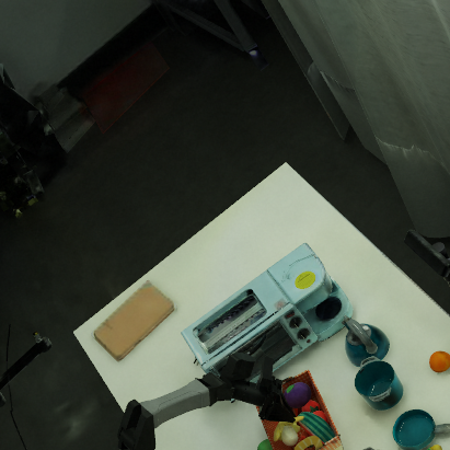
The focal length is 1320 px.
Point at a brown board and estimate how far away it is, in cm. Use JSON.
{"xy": [118, 332], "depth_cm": 428.8}
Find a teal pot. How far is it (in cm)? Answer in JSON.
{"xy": [388, 387], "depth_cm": 360.1}
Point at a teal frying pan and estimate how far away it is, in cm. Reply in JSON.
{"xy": [411, 430], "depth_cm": 347.2}
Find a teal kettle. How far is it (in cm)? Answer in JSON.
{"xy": [373, 348], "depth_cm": 363.8}
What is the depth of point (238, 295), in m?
3.83
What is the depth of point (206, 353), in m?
3.78
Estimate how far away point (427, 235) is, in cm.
480.9
